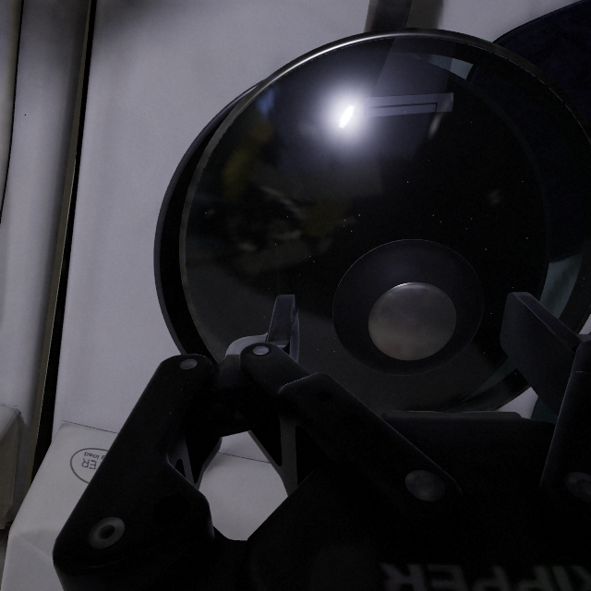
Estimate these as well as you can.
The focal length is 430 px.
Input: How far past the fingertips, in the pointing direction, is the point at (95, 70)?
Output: 15 centimeters.
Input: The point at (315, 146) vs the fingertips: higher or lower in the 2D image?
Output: The point at (315, 146) is higher in the 2D image.
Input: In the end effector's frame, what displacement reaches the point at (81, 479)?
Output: Travel 21 centimeters to the left, 20 centimeters down and 9 centimeters forward.
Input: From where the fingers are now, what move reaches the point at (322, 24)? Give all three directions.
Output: The move is 3 centimeters to the left, 12 centimeters up and 16 centimeters forward.
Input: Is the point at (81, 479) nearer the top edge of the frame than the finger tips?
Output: No.
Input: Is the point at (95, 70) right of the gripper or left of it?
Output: For the point at (95, 70), it's left.
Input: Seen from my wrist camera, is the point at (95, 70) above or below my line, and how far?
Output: Nudge it 9 centimeters up.
